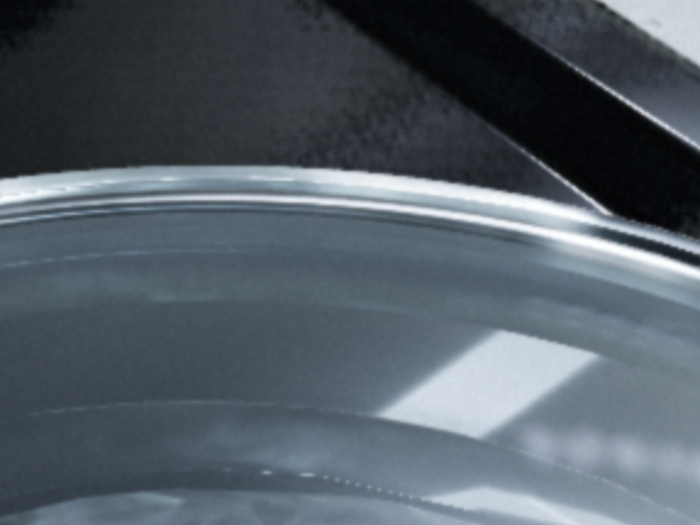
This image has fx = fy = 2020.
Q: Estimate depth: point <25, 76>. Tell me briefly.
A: Around 27.3 centimetres.
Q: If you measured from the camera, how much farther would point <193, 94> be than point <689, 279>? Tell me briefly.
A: 9.2 centimetres.
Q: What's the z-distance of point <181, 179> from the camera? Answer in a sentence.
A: It's roughly 18.9 centimetres from the lens.
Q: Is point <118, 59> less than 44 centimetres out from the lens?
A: Yes
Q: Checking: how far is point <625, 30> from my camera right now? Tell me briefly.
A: Looks like 26.8 centimetres.
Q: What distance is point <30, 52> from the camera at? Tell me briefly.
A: Somewhere near 27.7 centimetres.
